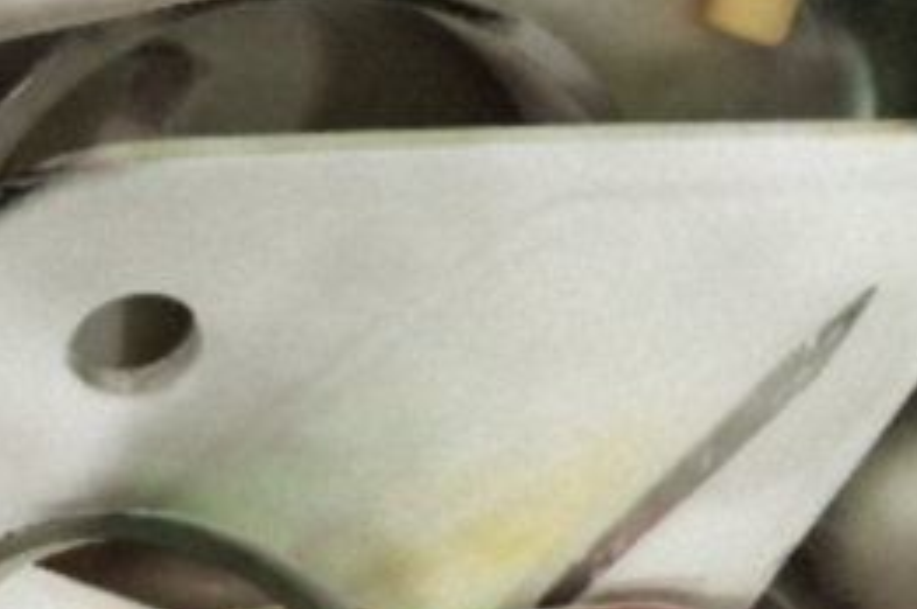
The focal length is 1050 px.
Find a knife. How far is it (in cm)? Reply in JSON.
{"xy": [624, 533], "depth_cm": 27.9}
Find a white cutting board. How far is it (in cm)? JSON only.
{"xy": [575, 274], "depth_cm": 19.8}
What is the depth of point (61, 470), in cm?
18.1
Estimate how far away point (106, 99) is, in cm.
25.4
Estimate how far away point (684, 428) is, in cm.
25.6
